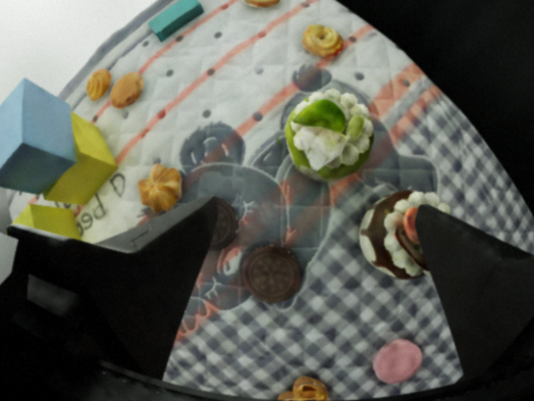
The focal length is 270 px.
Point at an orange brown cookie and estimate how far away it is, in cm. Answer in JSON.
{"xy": [119, 98], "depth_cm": 22.3}
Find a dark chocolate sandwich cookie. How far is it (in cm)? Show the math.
Position in the image: (264, 269)
Edge pixels: (241, 274), (300, 274)
Size in the image = 300 - 241 = 59 px
Actual size ≈ 4.7 cm
Depth = focal length · actual size / size in the image = 270 · 4.7 / 59 = 21.5 cm
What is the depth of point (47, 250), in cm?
3.5
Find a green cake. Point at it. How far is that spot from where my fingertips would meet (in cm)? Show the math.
Where the fingertips would meet: pixel (319, 212), depth ≈ 11.1 cm
Green cake: pixel (328, 144), depth ≈ 17.0 cm
Forward = object depth - fingertip depth = 17.0 - 11.1 = 5.9 cm
Right of the fingertips ≈ 0.9 cm
Down from the fingertips ≈ -3.7 cm
Straight-line distance = √(forward² + right² + down²) = √(5.9² + 0.9² + (-3.7)²) = 7.0 cm
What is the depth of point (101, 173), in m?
0.20
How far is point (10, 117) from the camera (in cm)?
10.3
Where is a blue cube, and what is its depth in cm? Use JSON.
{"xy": [31, 111], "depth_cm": 11.3}
